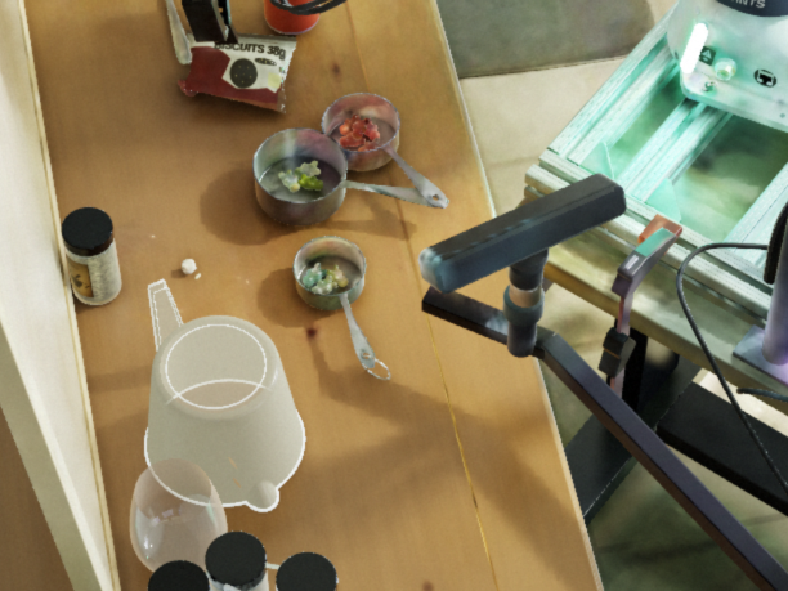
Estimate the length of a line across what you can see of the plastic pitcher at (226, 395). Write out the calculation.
Actual span ≈ 11.8 cm
Endpoints: (149, 394), (292, 397)
Span in pixels = √((292 - 149)² + (397 - 394)²) = 143 px
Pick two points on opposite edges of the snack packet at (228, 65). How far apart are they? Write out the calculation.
Actual span ≈ 8.9 cm
Endpoints: (190, 59), (285, 74)
Span in pixels = √((285 - 190)² + (74 - 59)²) = 96 px
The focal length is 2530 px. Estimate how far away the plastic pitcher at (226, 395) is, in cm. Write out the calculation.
Depth = focal length · actual span / span in pixels = 2530 · 11.8 / 143 = 208.8 cm
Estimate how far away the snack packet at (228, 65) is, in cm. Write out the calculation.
Depth = focal length · actual span / span in pixels = 2530 · 8.9 / 96 = 234.6 cm
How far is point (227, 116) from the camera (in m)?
2.355
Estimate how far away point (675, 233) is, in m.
2.357
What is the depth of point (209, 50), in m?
2.349
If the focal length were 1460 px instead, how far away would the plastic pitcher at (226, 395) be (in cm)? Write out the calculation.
Depth = focal length · actual span / span in pixels = 1460 · 11.8 / 143 = 120.5 cm
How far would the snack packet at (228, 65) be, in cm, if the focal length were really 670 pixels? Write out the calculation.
Depth = focal length · actual span / span in pixels = 670 · 8.9 / 96 = 62.1 cm
